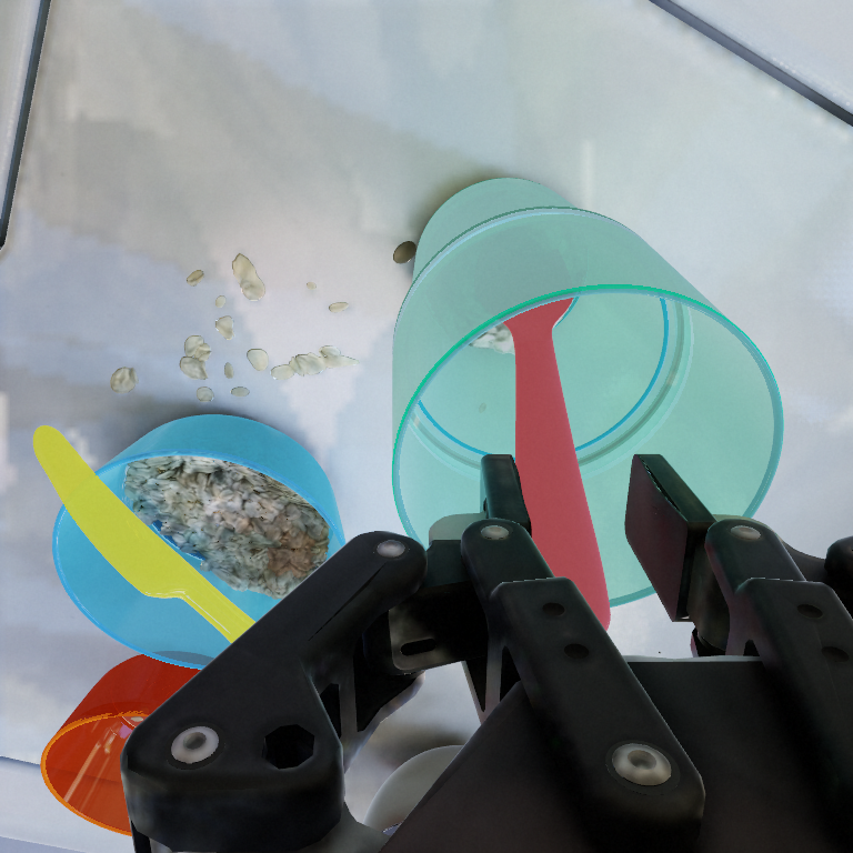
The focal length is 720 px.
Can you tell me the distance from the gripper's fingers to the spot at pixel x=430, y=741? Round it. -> 32 cm
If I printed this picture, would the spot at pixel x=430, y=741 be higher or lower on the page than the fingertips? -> lower
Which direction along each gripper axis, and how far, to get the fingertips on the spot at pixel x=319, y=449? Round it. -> left by 8 cm, down by 4 cm, forward by 14 cm
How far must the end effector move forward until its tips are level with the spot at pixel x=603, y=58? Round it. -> 11 cm
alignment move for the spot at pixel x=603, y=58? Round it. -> right by 3 cm, up by 11 cm
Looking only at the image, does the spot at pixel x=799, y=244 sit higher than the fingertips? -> yes
